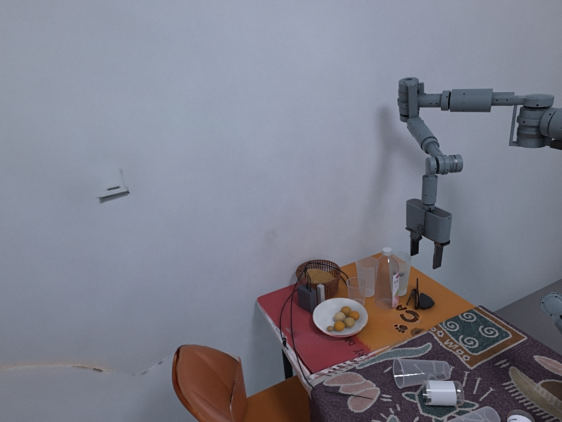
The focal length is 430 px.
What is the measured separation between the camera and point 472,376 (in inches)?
47.48

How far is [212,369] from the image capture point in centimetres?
128.7

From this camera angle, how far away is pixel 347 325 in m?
1.429

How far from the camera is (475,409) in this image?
3.637 feet

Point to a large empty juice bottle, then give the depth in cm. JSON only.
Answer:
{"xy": [382, 294], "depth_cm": 149.0}

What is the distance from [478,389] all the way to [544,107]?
835 millimetres

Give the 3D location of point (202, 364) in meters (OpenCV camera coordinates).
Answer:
(-0.232, 0.452, 1.260)

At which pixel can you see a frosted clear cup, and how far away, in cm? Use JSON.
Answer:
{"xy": [408, 368], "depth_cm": 116.2}

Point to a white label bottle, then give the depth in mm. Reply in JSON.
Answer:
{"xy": [452, 394], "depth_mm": 1097}

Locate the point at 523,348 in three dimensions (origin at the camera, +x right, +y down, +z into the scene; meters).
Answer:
(0.724, 0.411, 1.279)

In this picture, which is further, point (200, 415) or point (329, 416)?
point (329, 416)

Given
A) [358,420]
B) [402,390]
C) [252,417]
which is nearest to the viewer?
[358,420]

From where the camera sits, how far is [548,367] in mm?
1209

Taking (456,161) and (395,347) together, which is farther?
(395,347)

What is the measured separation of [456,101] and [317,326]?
856mm

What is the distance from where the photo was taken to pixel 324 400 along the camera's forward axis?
1170 millimetres

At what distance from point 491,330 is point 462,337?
10.1cm

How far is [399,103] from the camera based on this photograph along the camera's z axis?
4.802 ft

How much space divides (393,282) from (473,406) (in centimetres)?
45.2

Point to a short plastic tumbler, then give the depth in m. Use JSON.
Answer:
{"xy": [355, 291], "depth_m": 1.506}

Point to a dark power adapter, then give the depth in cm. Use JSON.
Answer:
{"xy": [310, 296], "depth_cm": 150.3}

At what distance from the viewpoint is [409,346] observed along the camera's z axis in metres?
1.314
